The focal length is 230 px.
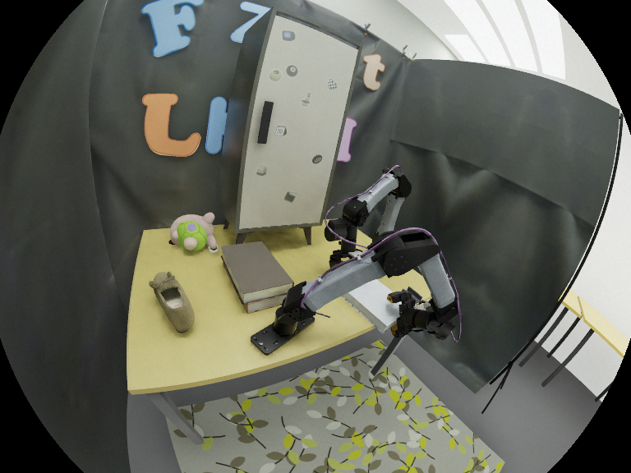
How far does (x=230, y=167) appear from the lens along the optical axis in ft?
2.646

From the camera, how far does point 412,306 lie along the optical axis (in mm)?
654

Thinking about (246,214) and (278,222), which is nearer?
(246,214)

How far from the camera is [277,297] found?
2.223 feet

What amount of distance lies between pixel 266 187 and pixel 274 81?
1.229ft

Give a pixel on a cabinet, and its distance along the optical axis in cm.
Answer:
[280, 62], 58.6 cm

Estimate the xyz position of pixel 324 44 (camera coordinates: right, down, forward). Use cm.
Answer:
(3.1, -68.9, 61.7)

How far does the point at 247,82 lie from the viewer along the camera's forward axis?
2.056 feet

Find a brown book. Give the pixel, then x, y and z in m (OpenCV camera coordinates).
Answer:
(269, 302), at (-0.139, 0.202, 0.668)

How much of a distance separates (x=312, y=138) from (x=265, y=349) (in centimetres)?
71.8

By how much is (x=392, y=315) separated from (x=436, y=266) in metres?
0.302

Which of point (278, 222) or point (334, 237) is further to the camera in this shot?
point (278, 222)

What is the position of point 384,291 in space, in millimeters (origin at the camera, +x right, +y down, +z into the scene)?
(259, 204, 808)

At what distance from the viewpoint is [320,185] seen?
3.029 feet

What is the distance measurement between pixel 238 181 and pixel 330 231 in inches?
13.90

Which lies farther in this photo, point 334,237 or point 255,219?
point 255,219

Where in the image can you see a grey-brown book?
[248,265]

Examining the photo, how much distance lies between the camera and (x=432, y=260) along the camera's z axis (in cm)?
44.8

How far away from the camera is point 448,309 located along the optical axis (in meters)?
0.506

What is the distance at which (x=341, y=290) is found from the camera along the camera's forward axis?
19.71 inches

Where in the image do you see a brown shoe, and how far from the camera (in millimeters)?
(171, 292), 596 millimeters
